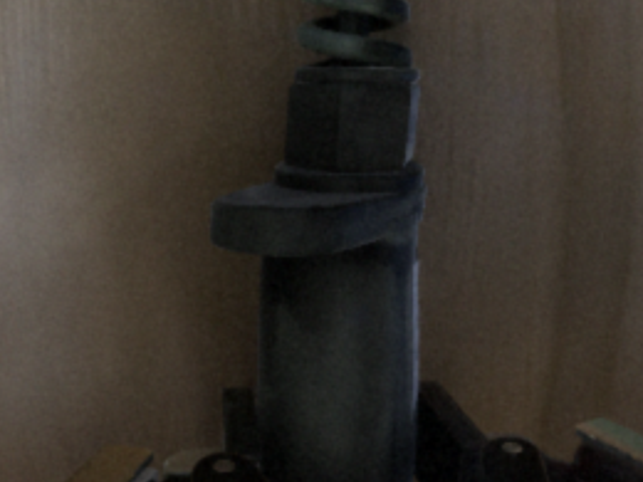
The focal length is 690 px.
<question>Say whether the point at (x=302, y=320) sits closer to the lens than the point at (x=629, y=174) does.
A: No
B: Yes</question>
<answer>B: Yes</answer>
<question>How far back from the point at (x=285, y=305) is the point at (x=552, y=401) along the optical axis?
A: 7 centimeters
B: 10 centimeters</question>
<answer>A: 7 centimeters</answer>
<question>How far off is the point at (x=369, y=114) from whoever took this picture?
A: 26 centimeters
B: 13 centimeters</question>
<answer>B: 13 centimeters</answer>
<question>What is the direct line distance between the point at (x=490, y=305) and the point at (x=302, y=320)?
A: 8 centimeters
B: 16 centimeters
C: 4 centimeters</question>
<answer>A: 8 centimeters</answer>
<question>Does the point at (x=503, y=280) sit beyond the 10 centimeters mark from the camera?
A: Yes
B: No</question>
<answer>A: Yes</answer>
